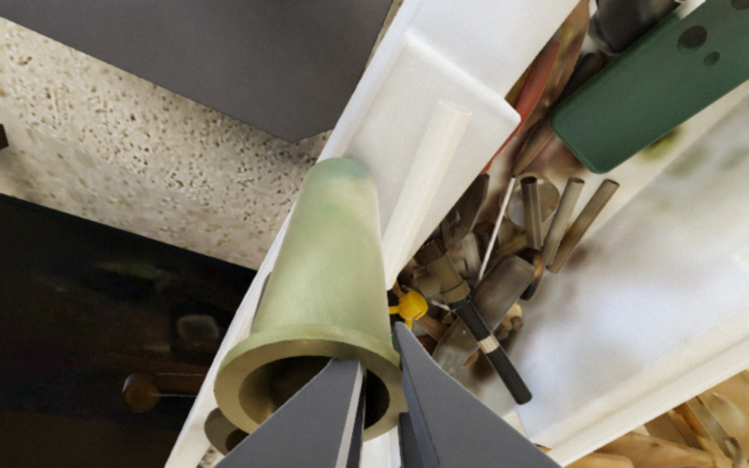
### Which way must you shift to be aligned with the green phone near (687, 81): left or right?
Right, judging by the image.

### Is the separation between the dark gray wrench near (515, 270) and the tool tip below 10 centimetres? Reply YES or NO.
NO

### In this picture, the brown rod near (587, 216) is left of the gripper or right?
Right.

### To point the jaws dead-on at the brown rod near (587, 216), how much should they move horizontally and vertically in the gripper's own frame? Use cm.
To center the brown rod near (587, 216) on the tool axis, the gripper moves 21.6 centimetres right and 5.9 centimetres down.

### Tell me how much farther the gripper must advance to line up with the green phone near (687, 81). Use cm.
Still 19.9 centimetres.

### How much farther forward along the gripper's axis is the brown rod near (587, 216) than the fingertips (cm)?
About 24.8 centimetres along the axis.

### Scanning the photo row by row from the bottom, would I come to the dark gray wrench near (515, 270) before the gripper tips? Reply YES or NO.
NO.

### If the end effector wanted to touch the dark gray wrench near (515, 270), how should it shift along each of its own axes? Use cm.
Move the gripper 13.8 centimetres right, 10.4 centimetres down and 21.6 centimetres forward.

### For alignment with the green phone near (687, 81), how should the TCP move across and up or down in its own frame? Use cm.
To center the green phone near (687, 81) on the tool axis, the gripper moves 23.1 centimetres right and 7.0 centimetres up.

